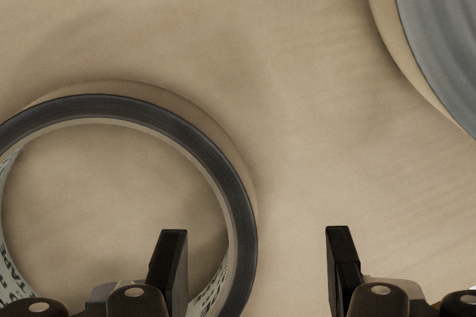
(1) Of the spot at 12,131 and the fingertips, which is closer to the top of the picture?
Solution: the spot at 12,131
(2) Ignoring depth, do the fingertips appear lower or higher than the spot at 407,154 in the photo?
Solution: lower
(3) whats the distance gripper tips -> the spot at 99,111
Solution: 62 millimetres
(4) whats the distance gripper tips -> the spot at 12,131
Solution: 79 millimetres
